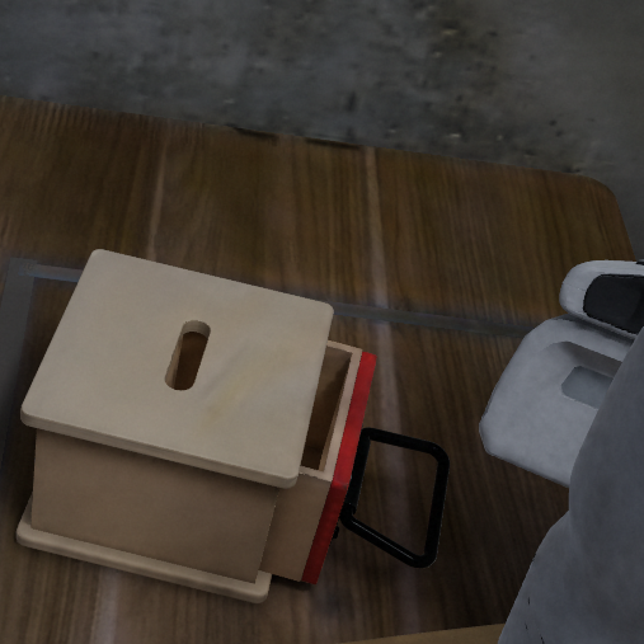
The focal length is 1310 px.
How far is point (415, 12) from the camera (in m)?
1.043
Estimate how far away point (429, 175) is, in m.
1.104
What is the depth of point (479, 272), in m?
1.018
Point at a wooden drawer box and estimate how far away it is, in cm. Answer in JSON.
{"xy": [228, 471], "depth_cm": 68.6}
